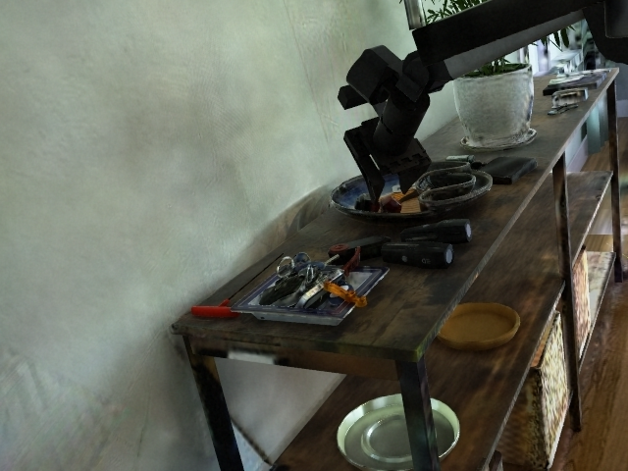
Operator: Depth of pixel 304,116 minus depth of the black torch at pixel 438,250? Reply in plain English.
Robot: Looks like 0.322 metres.
Operator: Which is at a greater distance from the camera, the wallet at pixel 497,169 or pixel 219,369? Reply in plain English.
Robot: It would be the wallet at pixel 497,169.
Operator: Could you estimate how far pixel 454,318 is from the camera? Reply in plain English.
Robot: About 1.435 metres.
